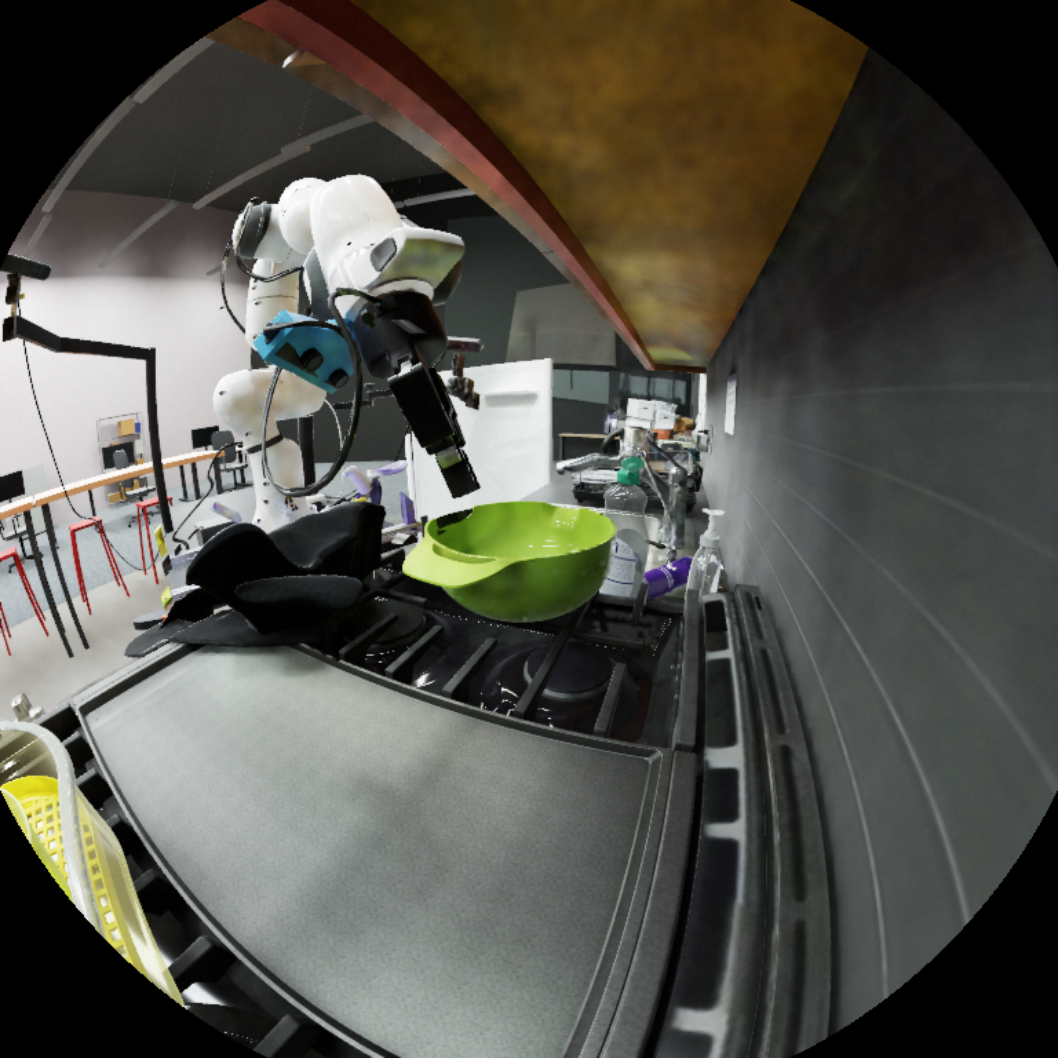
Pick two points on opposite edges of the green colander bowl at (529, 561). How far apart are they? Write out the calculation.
Real span ≈ 17.7 cm
Opposite edges: (403, 562), (613, 562)
Span in the image = 613 - 403 = 210 px
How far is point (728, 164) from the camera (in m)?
0.22
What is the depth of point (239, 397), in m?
0.57
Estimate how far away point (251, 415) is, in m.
0.61
